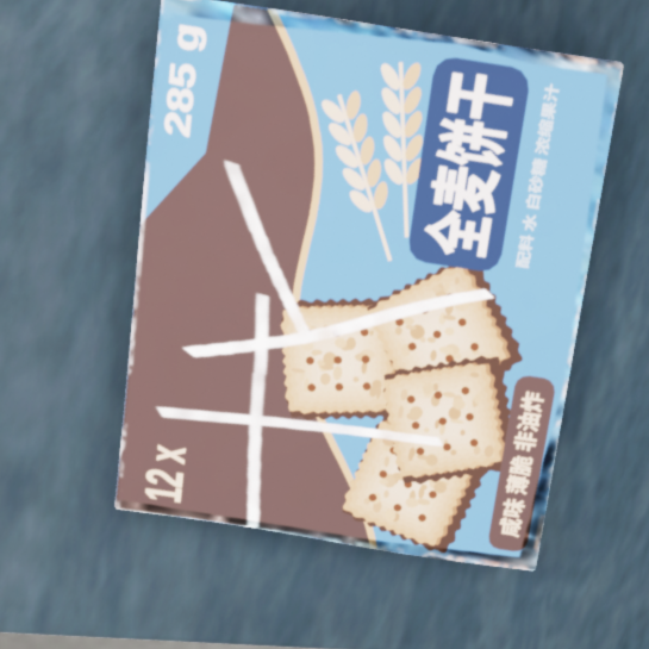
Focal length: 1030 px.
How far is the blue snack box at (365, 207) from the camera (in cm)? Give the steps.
True span ≈ 16.6 cm
Opposite edges: (314, 538), (393, 27)
Apparent span = √((393 − 314)² + (538 − 27)²) = 517 px
Depth = focal length × true span ÷ apparent span = 1030 × 16.6 ÷ 517 = 33.1 cm
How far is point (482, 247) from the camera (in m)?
0.33
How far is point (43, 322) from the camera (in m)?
0.38
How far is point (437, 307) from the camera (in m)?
0.33
